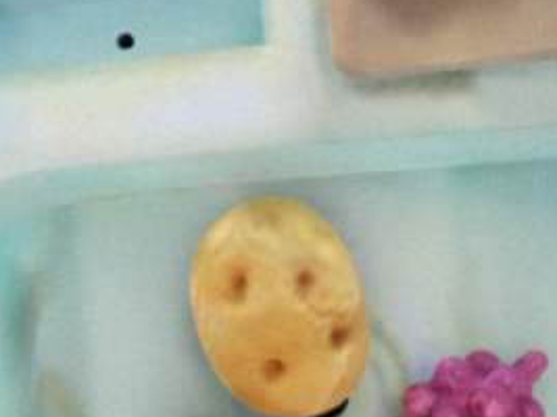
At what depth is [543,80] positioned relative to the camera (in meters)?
0.209

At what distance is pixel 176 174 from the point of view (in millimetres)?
235

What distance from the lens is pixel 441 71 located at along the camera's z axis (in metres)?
0.208

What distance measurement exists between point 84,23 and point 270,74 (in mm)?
75

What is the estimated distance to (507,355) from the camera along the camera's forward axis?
0.262m

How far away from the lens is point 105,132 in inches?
8.15

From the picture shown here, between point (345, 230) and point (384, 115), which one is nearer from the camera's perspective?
point (384, 115)

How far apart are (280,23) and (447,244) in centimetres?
10.2

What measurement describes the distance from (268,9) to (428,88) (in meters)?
0.048

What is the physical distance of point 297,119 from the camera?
208 millimetres

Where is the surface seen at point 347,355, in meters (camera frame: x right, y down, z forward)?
(0.021, 0.046, 0.234)

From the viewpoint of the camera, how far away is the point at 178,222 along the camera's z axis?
0.866ft

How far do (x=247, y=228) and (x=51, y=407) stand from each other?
0.321 ft

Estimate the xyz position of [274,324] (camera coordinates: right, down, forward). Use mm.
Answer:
(-1, 35, 227)

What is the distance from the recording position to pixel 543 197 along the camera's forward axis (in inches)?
10.45

